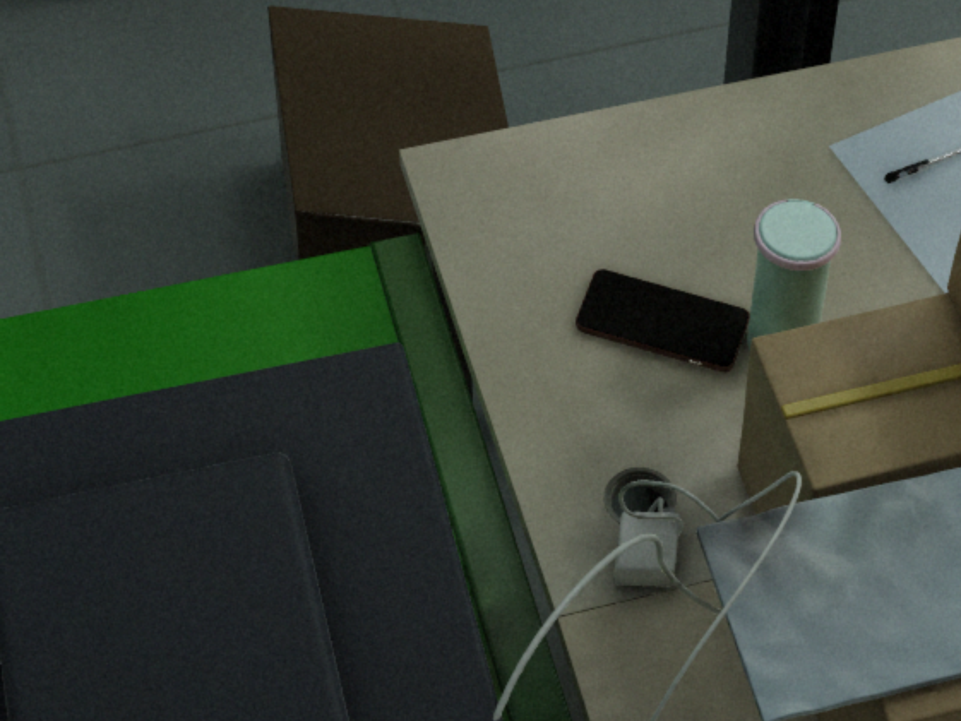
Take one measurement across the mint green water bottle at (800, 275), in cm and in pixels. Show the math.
True span ~ 7.0 cm
Edge pixels: (755, 272), (828, 277)
Span in the image = sqrt((828 - 755)**2 + (277 - 272)**2) = 73 px
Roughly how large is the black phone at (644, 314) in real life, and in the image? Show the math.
True span ~ 16.8 cm
Edge pixels: (584, 298), (741, 342)
Span in the image = sqrt((741 - 584)**2 + (342 - 298)**2) = 163 px
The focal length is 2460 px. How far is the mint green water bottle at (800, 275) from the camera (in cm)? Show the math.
Distance from the camera = focal length * true span / span in the image = 2460 * 7.0 / 73 = 235.9 cm
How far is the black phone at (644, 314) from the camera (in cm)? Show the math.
Distance from the camera = focal length * true span / span in the image = 2460 * 16.8 / 163 = 253.5 cm
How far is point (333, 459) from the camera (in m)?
2.06
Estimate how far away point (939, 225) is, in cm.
259.9
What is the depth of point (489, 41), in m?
3.29
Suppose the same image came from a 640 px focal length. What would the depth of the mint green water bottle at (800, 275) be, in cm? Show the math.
Distance from the camera = focal length * true span / span in the image = 640 * 7.0 / 73 = 61.4 cm
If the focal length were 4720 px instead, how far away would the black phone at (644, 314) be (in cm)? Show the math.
Distance from the camera = focal length * true span / span in the image = 4720 * 16.8 / 163 = 486.5 cm
